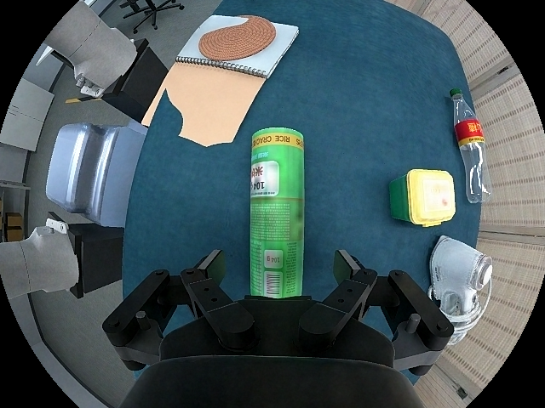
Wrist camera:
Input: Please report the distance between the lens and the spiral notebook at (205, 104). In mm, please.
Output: Looks like 275mm.
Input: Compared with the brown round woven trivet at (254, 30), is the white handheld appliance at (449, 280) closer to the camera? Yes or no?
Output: yes
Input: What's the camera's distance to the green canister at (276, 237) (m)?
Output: Close to 0.201m.
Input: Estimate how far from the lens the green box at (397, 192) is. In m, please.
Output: The depth is 0.234m.
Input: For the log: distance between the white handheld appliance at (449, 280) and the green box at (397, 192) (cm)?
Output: Best guess: 17.7cm.
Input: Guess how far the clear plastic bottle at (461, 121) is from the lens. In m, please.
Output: The camera is 0.218m from the clear plastic bottle at (461, 121).
